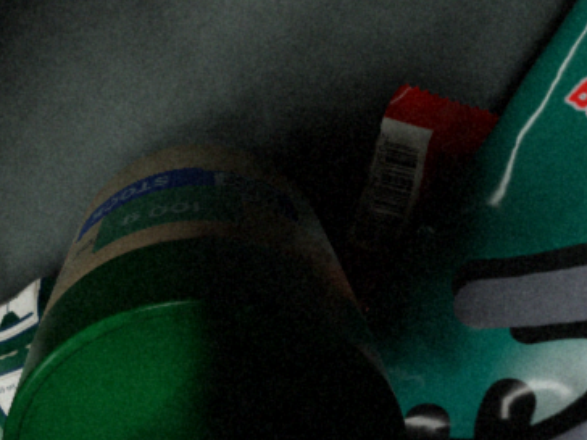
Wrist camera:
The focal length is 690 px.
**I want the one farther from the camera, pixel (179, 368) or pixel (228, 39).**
pixel (228, 39)

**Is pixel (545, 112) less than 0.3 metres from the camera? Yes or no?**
yes

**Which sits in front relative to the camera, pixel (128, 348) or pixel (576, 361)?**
pixel (128, 348)

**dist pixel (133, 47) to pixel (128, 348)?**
approx. 0.090 metres

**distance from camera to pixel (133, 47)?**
approx. 0.164 metres

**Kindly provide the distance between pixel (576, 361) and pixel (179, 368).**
approx. 0.112 metres

